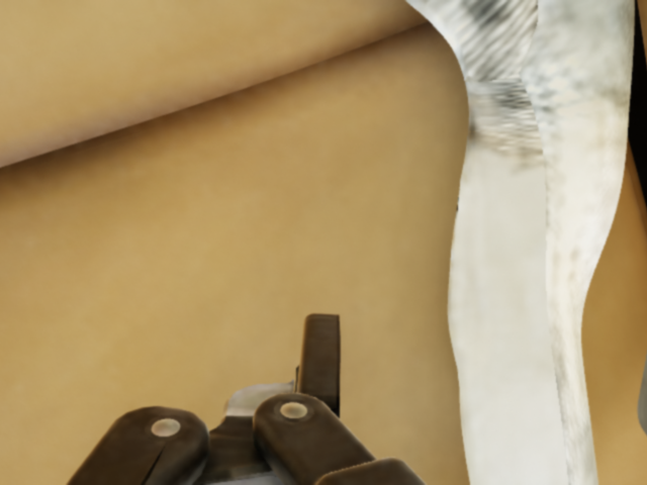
**Question:** The spot at x=344, y=31 vs the spot at x=1, y=24: how much deeper into the scene is the first? (Unit: mm)
**Answer:** approximately 34 millimeters

**Question:** So how far is the spot at x=255, y=0 from the spot at x=344, y=31? (Unit: mm)
**Answer:** approximately 30 millimeters

**Question:** What depth does the camera see the spot at x=425, y=272 at? (Unit: mm)
**Answer:** approximately 253 millimeters

**Question:** Compute the depth of the spot at x=255, y=0 in camera coordinates. (Unit: mm)
**Answer:** approximately 229 millimeters

